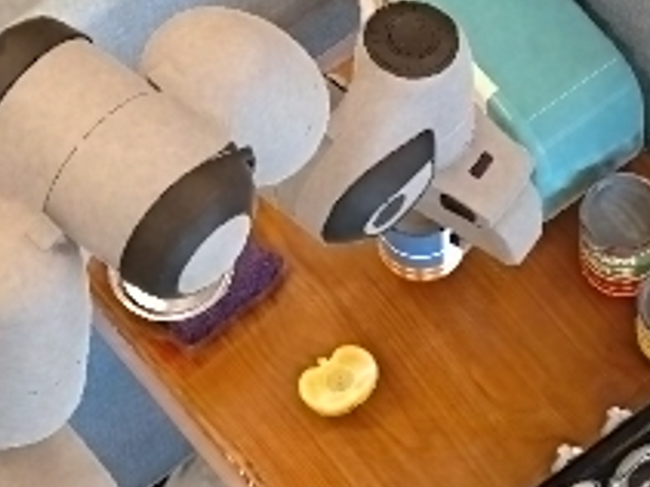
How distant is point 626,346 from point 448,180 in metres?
0.274

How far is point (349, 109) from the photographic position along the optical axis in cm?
402.8

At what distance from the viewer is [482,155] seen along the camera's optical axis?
4.147 metres

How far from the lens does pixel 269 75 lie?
3734 mm

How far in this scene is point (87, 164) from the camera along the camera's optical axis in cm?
365.6

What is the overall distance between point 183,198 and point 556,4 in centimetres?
71.7

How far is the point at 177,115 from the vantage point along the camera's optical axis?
12.092 feet

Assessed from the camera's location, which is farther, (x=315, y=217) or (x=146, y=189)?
(x=315, y=217)

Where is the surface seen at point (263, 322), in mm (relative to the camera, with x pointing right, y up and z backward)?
(-47, -61, -4359)

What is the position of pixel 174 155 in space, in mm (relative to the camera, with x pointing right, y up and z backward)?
(-98, 57, -3657)

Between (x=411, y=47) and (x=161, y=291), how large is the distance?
0.429 metres

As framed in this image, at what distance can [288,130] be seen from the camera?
12.399 feet

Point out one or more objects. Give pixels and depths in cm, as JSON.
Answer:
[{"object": "purple cloth", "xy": [241, 288], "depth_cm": 435.8}]

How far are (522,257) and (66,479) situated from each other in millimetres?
488

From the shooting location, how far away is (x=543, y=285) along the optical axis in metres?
4.361

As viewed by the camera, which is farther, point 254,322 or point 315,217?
point 254,322

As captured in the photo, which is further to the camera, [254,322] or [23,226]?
[254,322]

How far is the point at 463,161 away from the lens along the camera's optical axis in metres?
4.144
